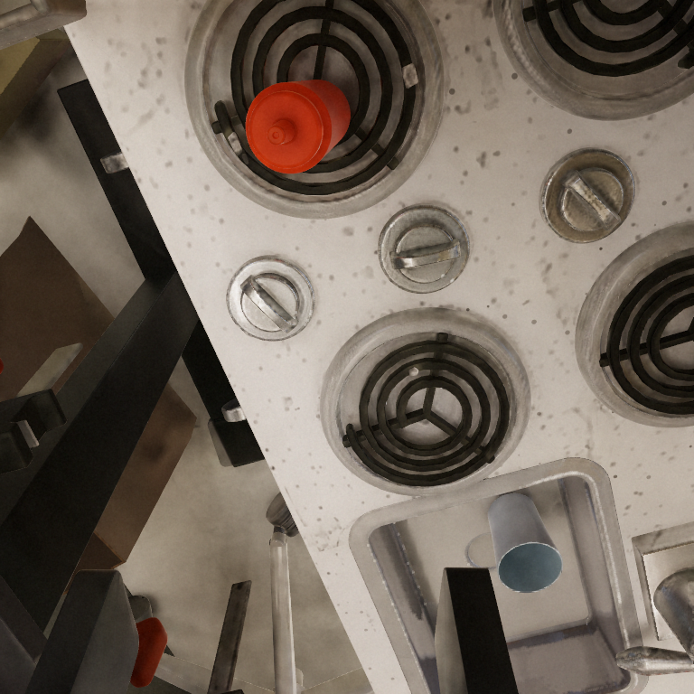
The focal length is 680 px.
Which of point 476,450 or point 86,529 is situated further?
point 86,529

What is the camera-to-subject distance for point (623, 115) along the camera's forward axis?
35.7 centimetres

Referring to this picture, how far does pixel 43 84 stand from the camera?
881 mm

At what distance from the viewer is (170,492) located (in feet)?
3.790

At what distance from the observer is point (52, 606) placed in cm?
48.5

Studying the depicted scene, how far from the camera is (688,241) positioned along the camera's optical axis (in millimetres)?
384

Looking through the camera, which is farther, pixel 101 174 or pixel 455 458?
pixel 101 174

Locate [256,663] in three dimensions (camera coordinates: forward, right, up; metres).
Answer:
(1.328, -0.176, -0.615)

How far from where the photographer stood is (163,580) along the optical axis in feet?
4.059

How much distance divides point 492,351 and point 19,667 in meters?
0.305

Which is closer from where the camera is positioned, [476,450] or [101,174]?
[476,450]

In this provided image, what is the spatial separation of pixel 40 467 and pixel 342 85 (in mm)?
364

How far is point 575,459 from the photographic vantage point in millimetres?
460

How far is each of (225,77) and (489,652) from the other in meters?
0.323

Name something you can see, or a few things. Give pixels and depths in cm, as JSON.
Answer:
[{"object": "faucet handle", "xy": [642, 662], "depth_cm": 49.7}, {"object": "red bottle", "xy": [275, 134], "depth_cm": 25.1}, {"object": "stove knob", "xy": [281, 309], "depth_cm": 39.8}]

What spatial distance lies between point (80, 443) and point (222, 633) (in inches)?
7.75

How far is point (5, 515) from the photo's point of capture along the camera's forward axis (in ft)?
1.542

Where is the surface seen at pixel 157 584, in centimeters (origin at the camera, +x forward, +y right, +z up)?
(124.1, -34.4, -43.1)
